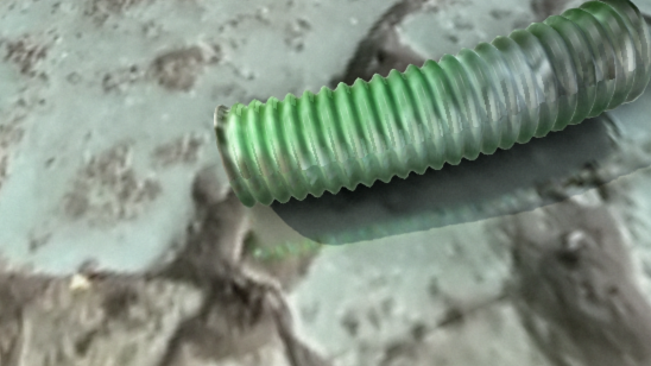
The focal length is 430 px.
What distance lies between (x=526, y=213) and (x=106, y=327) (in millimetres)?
132

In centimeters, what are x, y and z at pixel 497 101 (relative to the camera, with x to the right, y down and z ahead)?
(4.5, -2.1, 11.0)

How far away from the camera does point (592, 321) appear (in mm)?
114

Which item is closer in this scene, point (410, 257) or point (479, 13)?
point (410, 257)

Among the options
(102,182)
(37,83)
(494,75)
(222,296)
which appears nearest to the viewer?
(494,75)

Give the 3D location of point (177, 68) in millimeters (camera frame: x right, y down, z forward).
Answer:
(-57, -45, 170)

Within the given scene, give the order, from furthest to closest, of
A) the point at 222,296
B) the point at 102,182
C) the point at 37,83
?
1. the point at 37,83
2. the point at 102,182
3. the point at 222,296

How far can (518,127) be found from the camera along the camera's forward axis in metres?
0.113

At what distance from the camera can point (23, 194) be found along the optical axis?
0.525 ft

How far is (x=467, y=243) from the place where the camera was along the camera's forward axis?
12.7 centimetres

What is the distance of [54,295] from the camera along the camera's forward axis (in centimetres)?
14.3

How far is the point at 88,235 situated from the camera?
149mm

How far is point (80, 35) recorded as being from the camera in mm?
187

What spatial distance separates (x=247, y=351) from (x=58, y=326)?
0.198 ft

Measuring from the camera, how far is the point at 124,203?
0.151 m

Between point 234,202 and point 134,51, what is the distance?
8.2 centimetres

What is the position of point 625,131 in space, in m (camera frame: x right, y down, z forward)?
(0.093, -0.016, 0.129)

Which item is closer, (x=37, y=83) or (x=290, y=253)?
(x=290, y=253)

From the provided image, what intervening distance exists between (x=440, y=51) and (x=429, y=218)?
0.208ft

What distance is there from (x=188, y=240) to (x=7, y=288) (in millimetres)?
60

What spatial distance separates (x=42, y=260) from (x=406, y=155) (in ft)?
0.405

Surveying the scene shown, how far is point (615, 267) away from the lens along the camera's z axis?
0.387 ft
